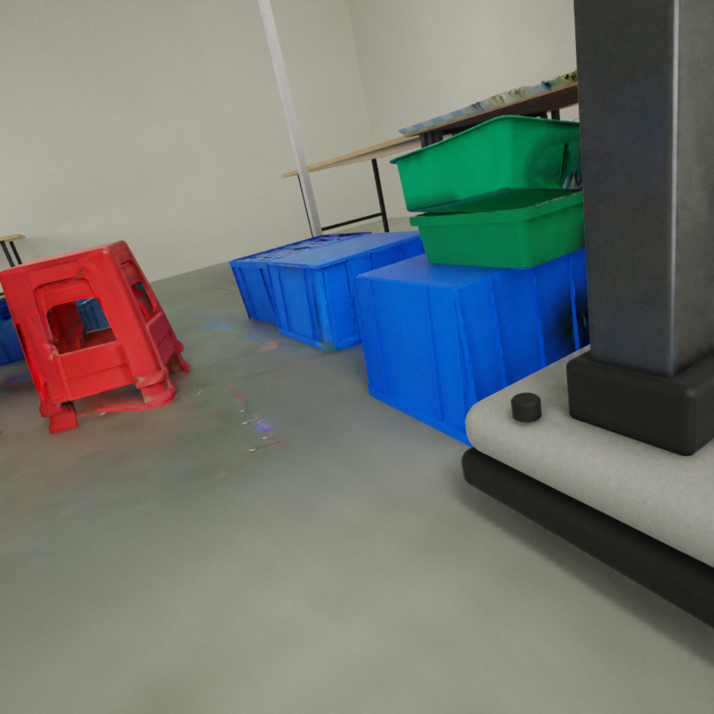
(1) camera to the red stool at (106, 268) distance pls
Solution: 152.5 centimetres from the camera.
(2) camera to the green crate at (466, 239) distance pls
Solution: 104.4 centimetres from the camera.
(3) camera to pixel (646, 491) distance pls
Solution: 53.6 centimetres from the camera.
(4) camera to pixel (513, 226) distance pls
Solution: 91.9 centimetres from the camera.
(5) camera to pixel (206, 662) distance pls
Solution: 66.9 centimetres from the camera.
